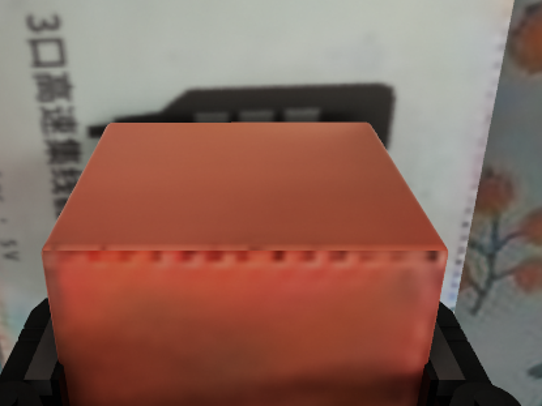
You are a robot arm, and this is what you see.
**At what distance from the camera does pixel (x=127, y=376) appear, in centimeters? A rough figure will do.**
Pixel (x=127, y=376) sits about 12 cm away.

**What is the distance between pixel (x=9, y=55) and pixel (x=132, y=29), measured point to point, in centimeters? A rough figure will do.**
About 4 cm apart.

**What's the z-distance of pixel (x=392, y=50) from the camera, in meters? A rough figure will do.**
Somewhere near 0.17 m.

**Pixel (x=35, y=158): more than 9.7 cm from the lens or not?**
Yes.

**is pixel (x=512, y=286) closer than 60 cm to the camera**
Yes.

